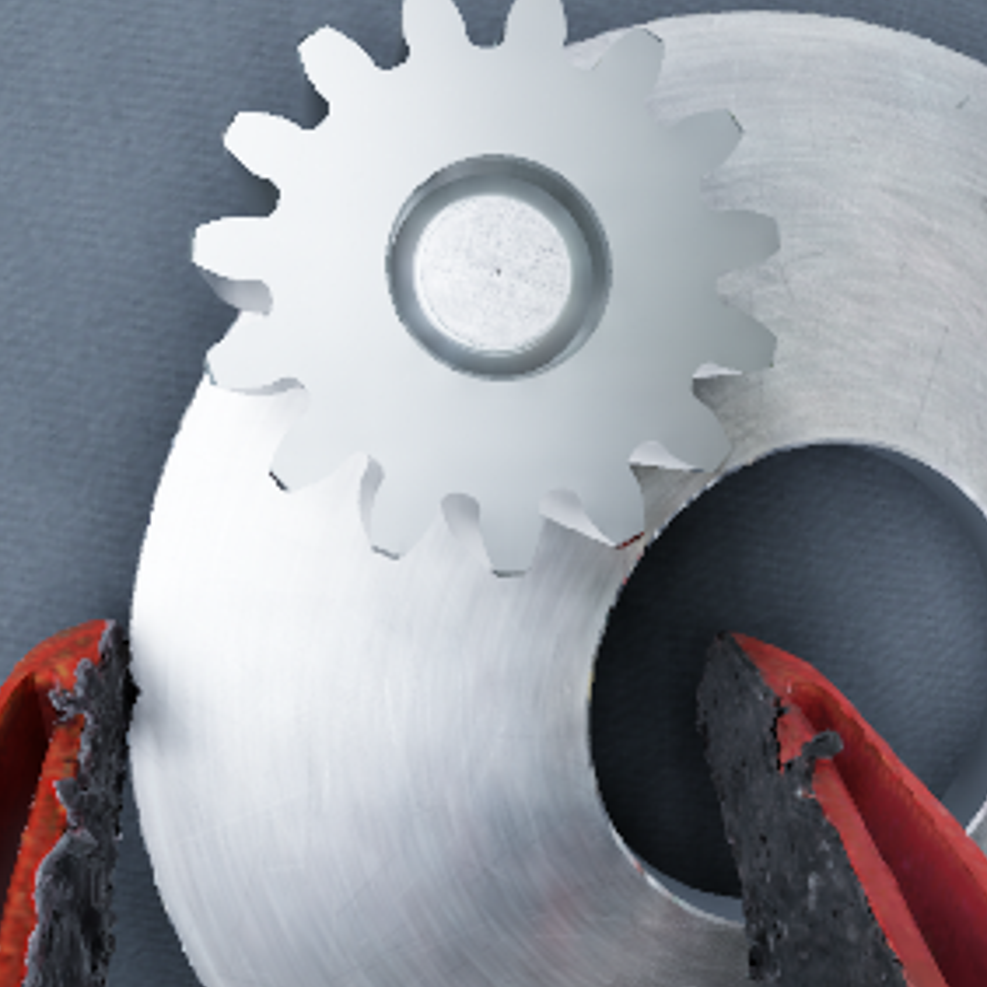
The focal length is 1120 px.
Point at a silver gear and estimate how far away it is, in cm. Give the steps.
Location: (659, 323)
Edges: (486, 49), (486, 566)
Span in pixels = 566 − 49 = 517 px
True span ≈ 3.6 cm
Distance from the camera = focal length × true span ÷ span in pixels = 1120 × 3.6 ÷ 517 = 7.8 cm
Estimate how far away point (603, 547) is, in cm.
10.1
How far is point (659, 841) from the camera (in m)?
0.110
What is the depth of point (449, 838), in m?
0.101
